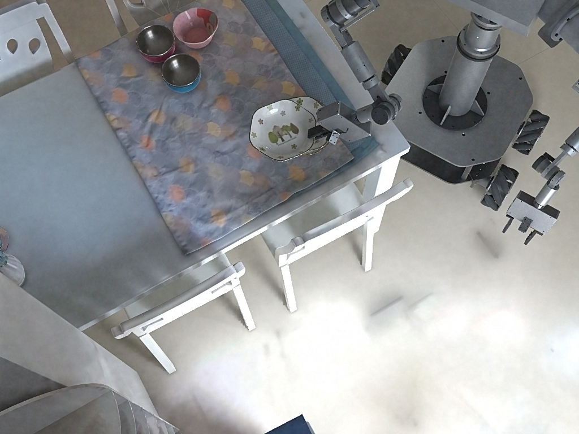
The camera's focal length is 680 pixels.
Q: Find the distance between the white chair located at (299, 231) and pixel (39, 108). Measure in m.
A: That's roughly 0.94m.
Q: The white chair located at (299, 231) is how far from the camera? Measure in m.
A: Looks like 2.34m.
Q: Please report the distance between the lens and the pink patterned bowl located at (191, 32). Measure in m.
A: I'd say 2.27m.
Q: If I'm looking through this camera, how far away is pixel (50, 64)? Measure in m.
A: Approximately 2.30m.
Q: What's the distance from my viewpoint to the blue steel bowl located at (186, 78)? Measure in m.
A: It's about 2.20m away.
